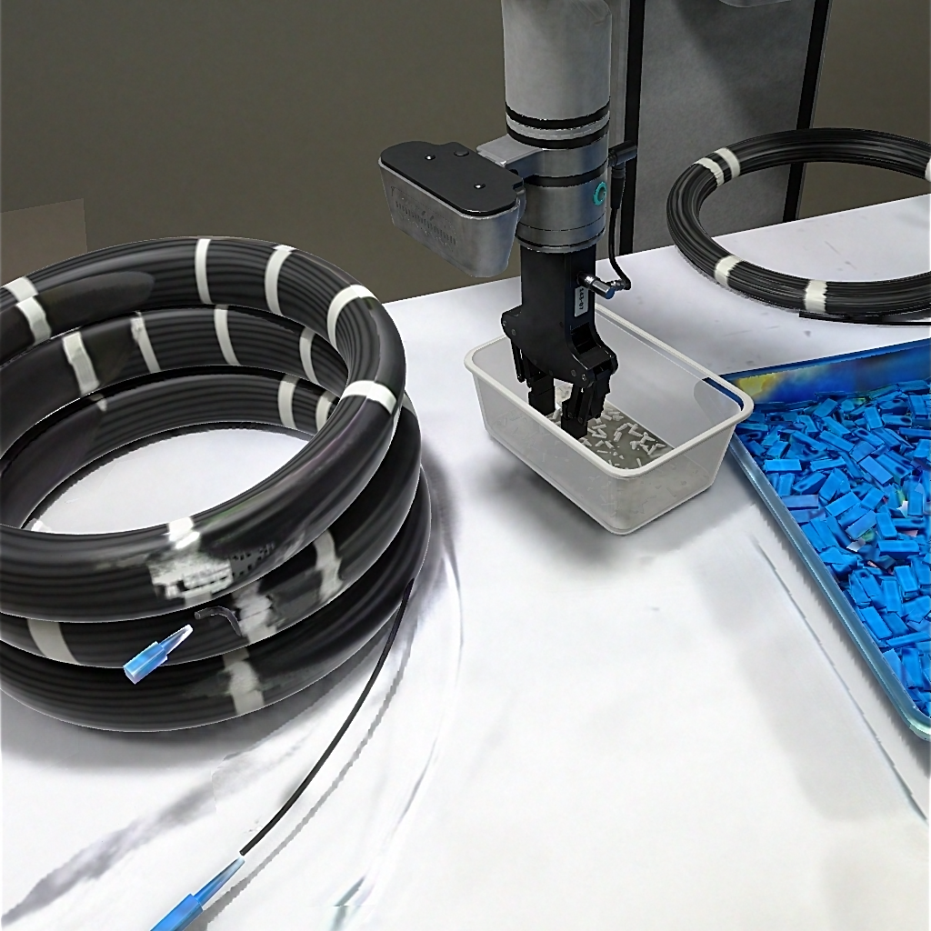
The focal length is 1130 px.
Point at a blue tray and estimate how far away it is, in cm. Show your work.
Pixel: (916, 356)
Endpoints: (824, 357), (830, 391)
Apparent size = sqrt((830 - 824)**2 + (391 - 357)**2) = 35 px
Real size ~ 2.6 cm
Distance = focal length * real size / apparent size = 1130 * 2.6 / 35 = 83.9 cm
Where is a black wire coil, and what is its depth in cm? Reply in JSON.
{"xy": [913, 163], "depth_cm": 106.1}
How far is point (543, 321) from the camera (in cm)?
70.6
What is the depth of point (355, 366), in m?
0.653
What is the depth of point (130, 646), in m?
0.584
